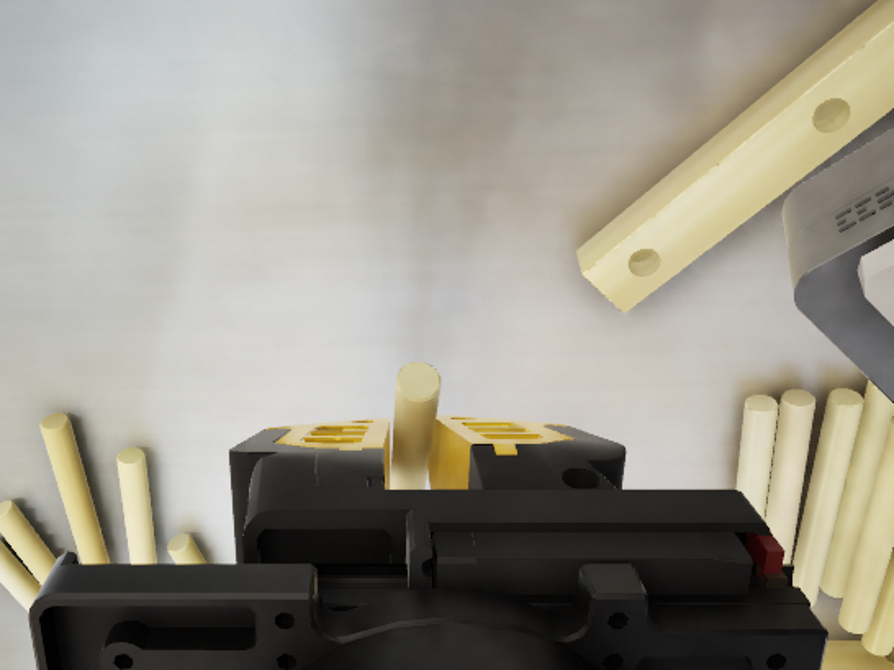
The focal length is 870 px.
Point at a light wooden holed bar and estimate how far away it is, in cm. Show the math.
Position in the image: (663, 235)
Opposite edges: (730, 122), (785, 190)
Size in pixels = sqrt((785 - 730)**2 + (190 - 122)**2) = 87 px
Physical size ~ 2.1 cm
Distance from the camera = focal length * physical size / size in pixels = 870 * 2.1 / 87 = 21.0 cm
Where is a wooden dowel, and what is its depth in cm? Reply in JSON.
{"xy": [411, 377], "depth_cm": 17.5}
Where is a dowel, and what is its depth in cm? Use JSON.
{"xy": [59, 449], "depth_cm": 28.1}
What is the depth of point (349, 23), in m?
0.211
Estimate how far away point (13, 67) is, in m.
0.223
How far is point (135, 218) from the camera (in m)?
0.244
